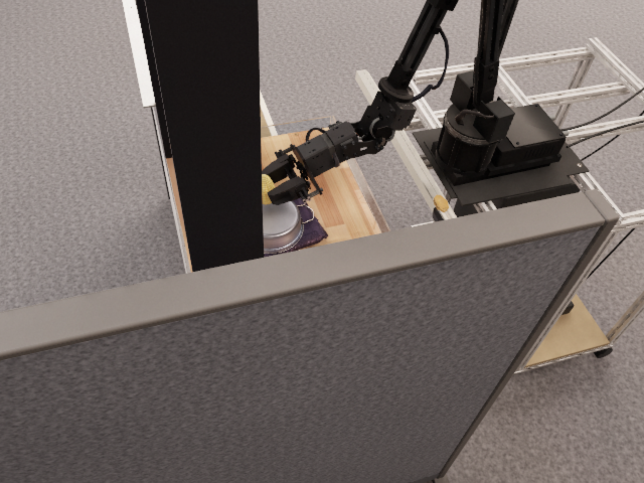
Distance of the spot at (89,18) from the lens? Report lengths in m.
2.27 m

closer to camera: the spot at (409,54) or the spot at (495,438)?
the spot at (409,54)

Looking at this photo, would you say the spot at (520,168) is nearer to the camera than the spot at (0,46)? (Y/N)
Y

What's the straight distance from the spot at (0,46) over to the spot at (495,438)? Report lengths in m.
2.06 m

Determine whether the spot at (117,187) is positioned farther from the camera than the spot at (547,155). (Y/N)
Y

